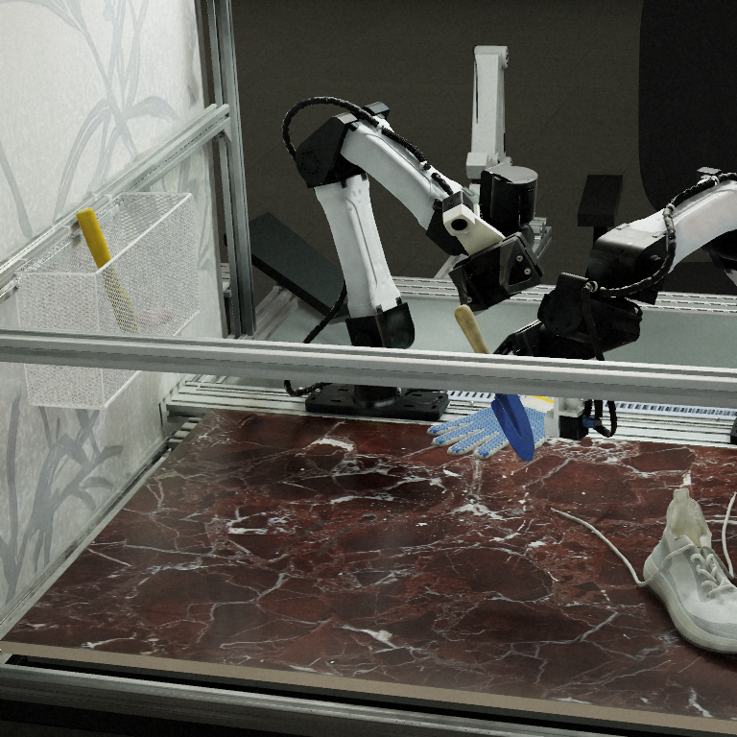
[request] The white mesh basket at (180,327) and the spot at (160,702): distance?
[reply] Measured point to point, the white mesh basket at (180,327) and the spot at (160,702) are 0.63 metres apart.
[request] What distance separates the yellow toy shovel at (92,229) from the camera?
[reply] Measured from the camera, the yellow toy shovel at (92,229) is 2.75 metres away.
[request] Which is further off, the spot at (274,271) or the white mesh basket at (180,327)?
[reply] Depth comparison of the spot at (274,271) and the white mesh basket at (180,327): the farther is the spot at (274,271).
